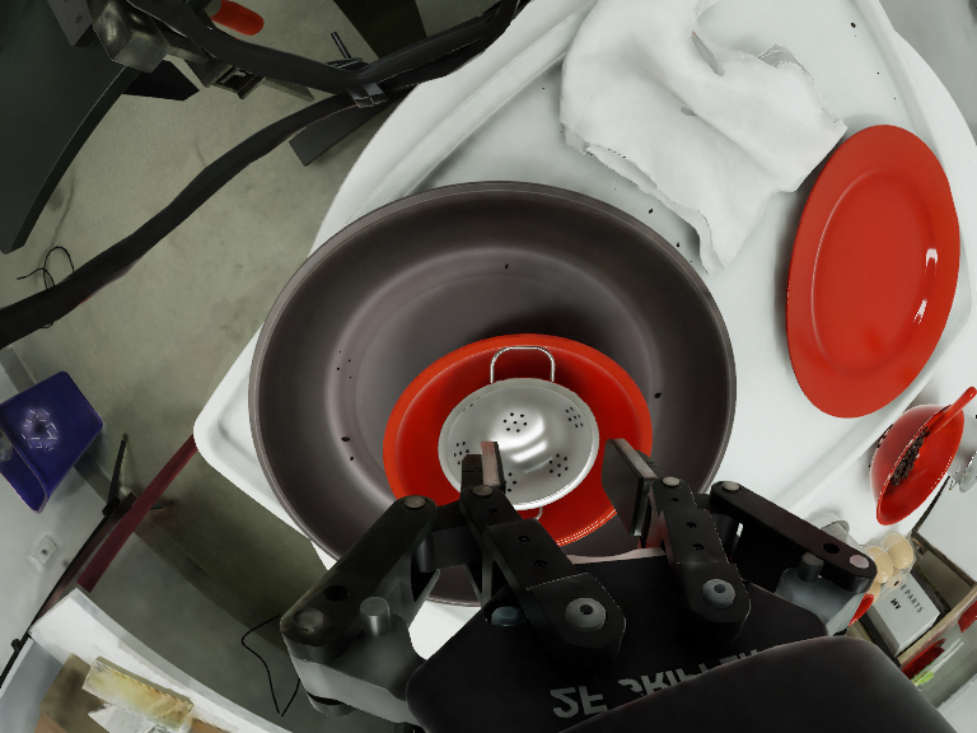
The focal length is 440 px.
- lateral gap from the fingertips to the spot at pixel (940, 223): Right: 39.6 centimetres
- forward end effector travel left to the spot at pixel (788, 495): 14.3 centimetres
- the red plate at pixel (847, 345) relative to gripper: Right: 29.6 centimetres, up: 2.5 centimetres, forward: 12.2 centimetres
- the white towel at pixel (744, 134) relative to gripper: Right: 12.1 centimetres, up: 15.6 centimetres, forward: 5.6 centimetres
